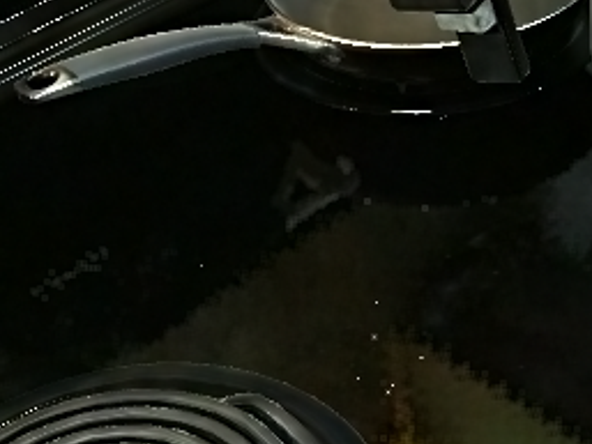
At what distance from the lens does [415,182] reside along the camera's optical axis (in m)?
0.87

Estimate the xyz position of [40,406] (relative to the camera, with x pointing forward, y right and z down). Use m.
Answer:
(0.747, -0.120, 0.086)

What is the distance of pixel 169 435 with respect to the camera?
0.71m

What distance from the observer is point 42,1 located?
41.32 inches

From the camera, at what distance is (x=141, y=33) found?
1.05 m

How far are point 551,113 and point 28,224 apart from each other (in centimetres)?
30.7

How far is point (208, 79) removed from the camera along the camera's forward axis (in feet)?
3.25

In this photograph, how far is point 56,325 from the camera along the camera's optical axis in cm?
80.4

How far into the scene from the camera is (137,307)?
807mm

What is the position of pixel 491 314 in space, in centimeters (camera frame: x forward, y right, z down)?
(76.7, 9.6, 4.5)

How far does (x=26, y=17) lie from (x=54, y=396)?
37.0cm

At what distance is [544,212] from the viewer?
0.83 metres

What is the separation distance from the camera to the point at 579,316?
0.76 metres

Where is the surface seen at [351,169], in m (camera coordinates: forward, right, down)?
(0.886, 0.031, -0.030)
